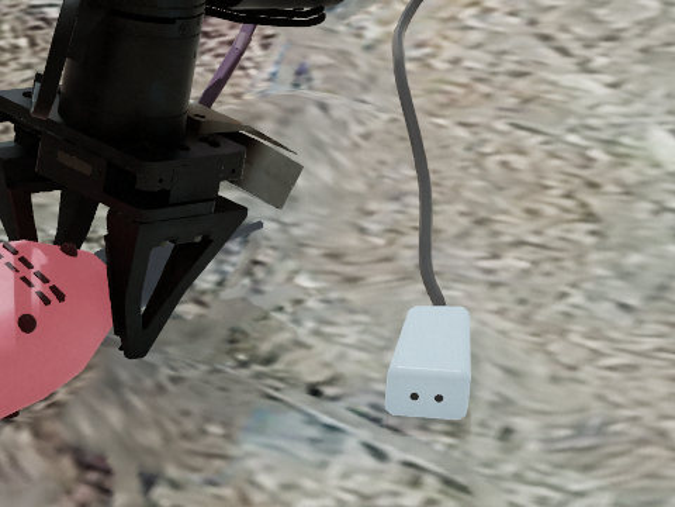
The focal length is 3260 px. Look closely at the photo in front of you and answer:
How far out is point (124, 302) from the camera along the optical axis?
1435 mm

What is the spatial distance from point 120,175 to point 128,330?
0.241 feet

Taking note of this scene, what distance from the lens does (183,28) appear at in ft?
4.650

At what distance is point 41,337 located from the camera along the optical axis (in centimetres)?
140.1

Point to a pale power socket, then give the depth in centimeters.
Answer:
(422,362), 145.7 centimeters

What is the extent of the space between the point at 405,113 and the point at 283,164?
0.181 m

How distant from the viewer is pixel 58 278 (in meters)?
1.423

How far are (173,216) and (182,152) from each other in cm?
2.8

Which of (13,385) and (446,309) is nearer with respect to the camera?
(13,385)

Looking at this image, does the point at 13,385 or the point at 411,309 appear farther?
the point at 411,309

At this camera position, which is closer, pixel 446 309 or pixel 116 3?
pixel 116 3

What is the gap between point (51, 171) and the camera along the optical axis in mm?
1435

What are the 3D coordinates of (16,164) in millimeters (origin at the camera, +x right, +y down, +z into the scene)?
(-144, -40, 1461)

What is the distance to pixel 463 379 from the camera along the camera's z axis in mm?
1452

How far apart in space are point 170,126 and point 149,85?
24 millimetres

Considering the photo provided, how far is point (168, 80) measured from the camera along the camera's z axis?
1422 millimetres

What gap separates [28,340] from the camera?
1.396m

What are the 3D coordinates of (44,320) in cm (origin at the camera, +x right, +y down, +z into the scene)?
(-12.6, 2.9, 140.3)
